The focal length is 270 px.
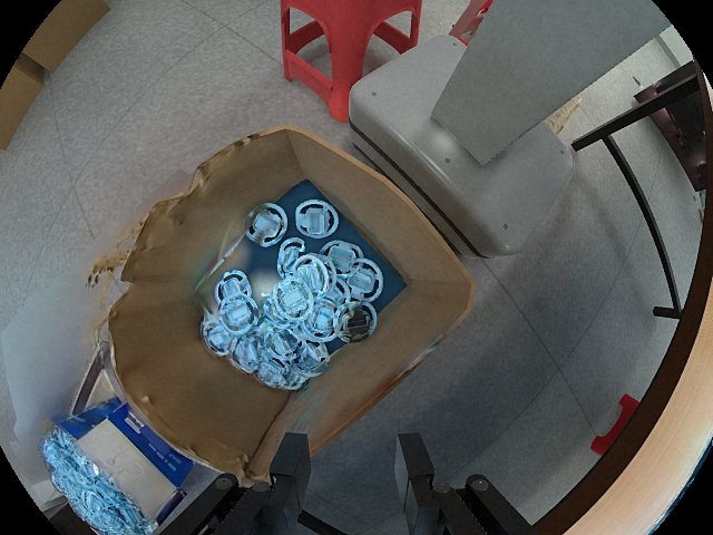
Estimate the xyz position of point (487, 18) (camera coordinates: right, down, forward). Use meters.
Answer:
(0.167, -0.317, 0.218)

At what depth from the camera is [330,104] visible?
2.396ft

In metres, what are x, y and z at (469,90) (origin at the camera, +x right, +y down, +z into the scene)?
(0.186, -0.290, 0.360)

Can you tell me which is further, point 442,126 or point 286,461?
point 442,126

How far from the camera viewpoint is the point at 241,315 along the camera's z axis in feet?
2.06

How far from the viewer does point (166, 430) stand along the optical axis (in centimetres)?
35.2

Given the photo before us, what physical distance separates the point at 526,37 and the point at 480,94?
0.477ft

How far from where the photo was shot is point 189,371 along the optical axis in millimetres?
546

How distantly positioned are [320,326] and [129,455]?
78.5cm

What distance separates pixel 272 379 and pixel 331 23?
2.859 ft

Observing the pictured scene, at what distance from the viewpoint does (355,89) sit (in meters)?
0.51

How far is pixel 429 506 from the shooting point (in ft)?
0.15

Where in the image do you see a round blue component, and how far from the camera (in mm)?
(325, 320), 631 mm

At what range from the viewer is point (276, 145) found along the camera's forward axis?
1.324 ft

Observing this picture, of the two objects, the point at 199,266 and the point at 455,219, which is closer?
the point at 455,219

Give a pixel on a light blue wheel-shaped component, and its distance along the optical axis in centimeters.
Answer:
(308,274), 59.8 centimeters

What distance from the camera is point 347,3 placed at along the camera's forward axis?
0.37 meters

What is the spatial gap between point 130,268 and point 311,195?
0.44 m

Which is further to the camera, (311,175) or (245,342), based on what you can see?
(245,342)
